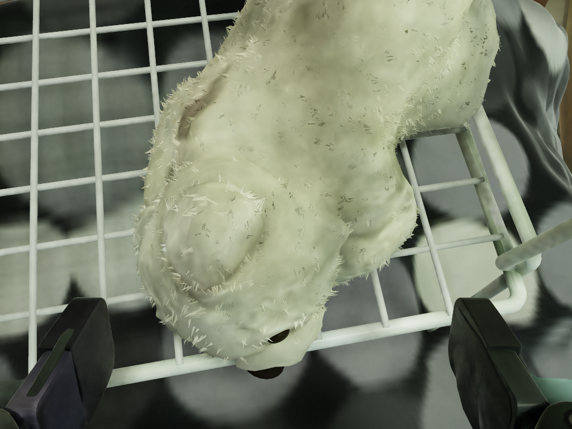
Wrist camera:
In the wrist camera's image, what's the vertical gap between point 137,403 and the gripper's pointing direction in cm? A rough figure will do. Answer in JSON. Count down as positive.
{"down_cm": 16}
Determine the lateral and vertical displacement of the end effector required to align it with the white wire shelf rack located at 93,28 in the gripper's frame. (Unit: cm) A rough figure will do. Answer in JSON. Positive means right and down.
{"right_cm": -9, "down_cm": -5}
What two moves in the plane normal to the approach direction would put the TCP in line with point 101,38 in cm? A rough figure will do. Answer in JSON. Use signs: + is right and down.
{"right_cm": -13, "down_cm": -4}
